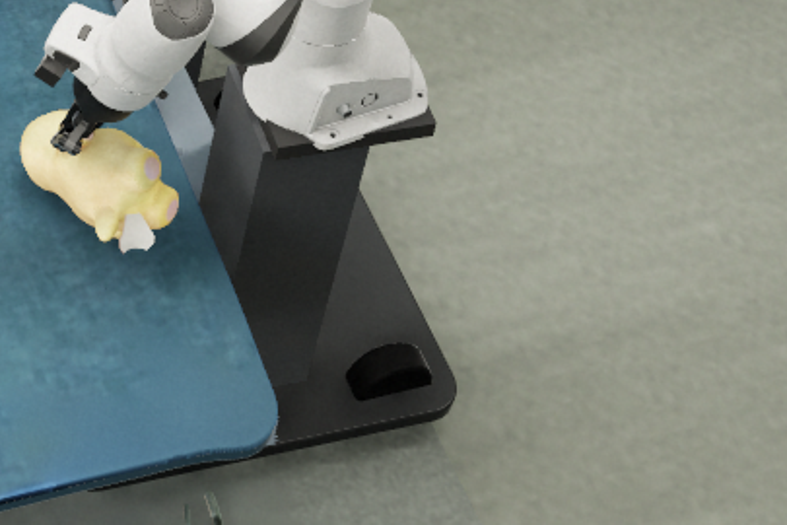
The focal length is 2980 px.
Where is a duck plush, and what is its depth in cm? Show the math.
Position in the image: (129, 201)
Edges: (70, 207), (131, 137)
Size in the image = √((131 − 70)² + (207 − 137)²) = 93 px
Actual size ≈ 10.8 cm
Distance from the camera = focal length × actual size ÷ size in the image = 2980 × 10.8 ÷ 93 = 346.1 cm
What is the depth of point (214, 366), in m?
3.31
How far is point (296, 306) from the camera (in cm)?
381.0
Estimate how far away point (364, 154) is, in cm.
360.7
